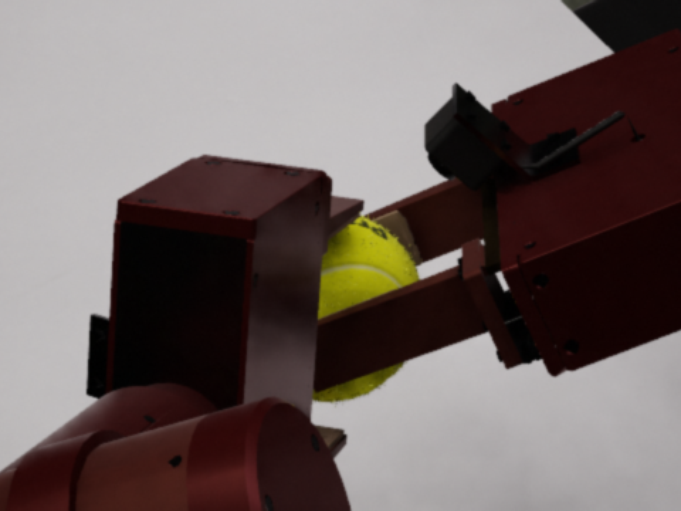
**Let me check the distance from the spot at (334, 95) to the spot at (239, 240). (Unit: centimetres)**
Approximately 50.8 centimeters.

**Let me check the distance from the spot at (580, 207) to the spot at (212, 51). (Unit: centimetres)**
Approximately 45.5 centimeters.

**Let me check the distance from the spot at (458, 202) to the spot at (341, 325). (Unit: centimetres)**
Approximately 8.2 centimeters.

